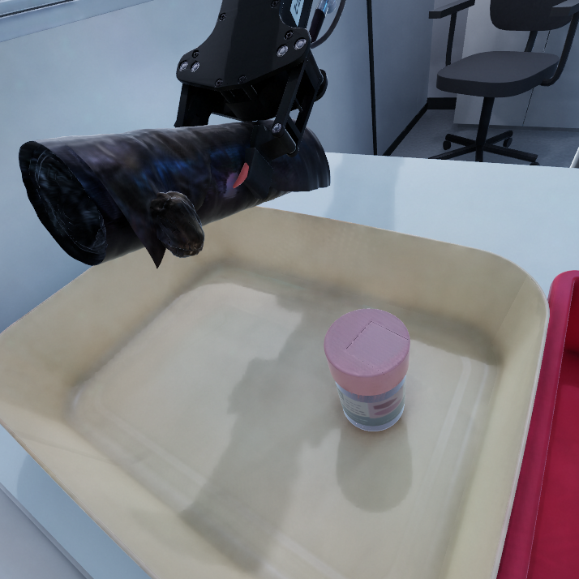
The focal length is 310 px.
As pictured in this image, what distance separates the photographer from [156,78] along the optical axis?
0.50 m

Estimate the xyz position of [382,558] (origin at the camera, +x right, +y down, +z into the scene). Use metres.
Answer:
(0.055, 0.157, 0.152)

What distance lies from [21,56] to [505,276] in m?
0.50

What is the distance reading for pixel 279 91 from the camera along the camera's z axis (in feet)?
0.66

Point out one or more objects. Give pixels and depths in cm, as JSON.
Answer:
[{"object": "black garbage bag roll", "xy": [98, 220], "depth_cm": 15.0}, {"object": "pink cap", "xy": [358, 352], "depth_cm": 16.6}]

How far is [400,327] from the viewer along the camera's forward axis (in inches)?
6.74

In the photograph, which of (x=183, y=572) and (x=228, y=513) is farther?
(x=228, y=513)

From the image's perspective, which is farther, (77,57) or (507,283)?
(77,57)

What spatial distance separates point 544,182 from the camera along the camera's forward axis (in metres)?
0.38

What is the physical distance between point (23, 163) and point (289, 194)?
0.40m

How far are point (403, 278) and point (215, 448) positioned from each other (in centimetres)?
20.6

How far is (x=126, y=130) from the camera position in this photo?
1.573 feet

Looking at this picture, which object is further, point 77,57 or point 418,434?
point 77,57

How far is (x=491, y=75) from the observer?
1473 mm

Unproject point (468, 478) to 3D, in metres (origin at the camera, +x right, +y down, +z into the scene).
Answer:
(0.113, 0.119, 0.163)

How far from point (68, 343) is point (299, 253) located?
8.88 inches

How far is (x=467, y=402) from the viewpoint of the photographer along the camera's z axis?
0.660 ft

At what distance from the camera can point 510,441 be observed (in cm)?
12.7
